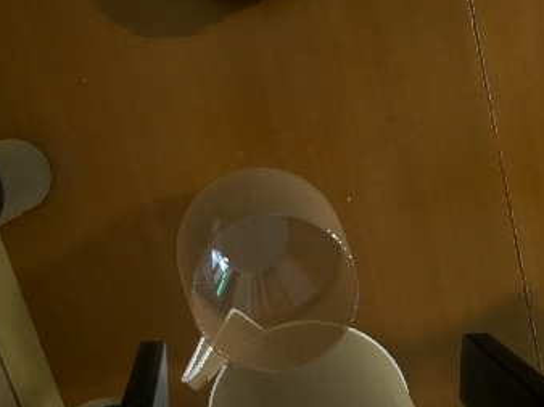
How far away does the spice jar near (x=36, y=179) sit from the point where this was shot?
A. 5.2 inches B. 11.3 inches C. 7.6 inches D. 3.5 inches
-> B
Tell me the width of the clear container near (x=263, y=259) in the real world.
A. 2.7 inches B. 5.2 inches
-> A
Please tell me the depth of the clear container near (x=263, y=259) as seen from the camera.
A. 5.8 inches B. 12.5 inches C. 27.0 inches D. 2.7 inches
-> B
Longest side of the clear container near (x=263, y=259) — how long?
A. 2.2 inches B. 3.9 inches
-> B
